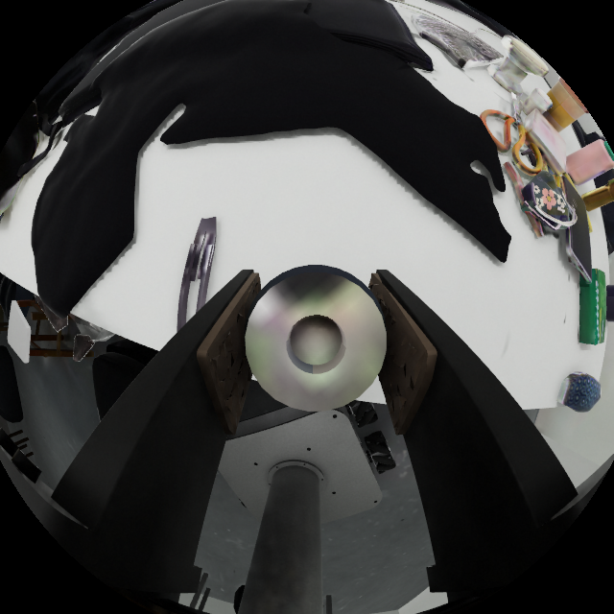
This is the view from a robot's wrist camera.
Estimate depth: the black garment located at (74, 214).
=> 17.4 centimeters
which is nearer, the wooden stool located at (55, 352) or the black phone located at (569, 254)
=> the black phone
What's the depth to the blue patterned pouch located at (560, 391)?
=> 16.8 centimeters
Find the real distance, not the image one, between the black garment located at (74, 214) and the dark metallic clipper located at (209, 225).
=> 21.1 centimeters
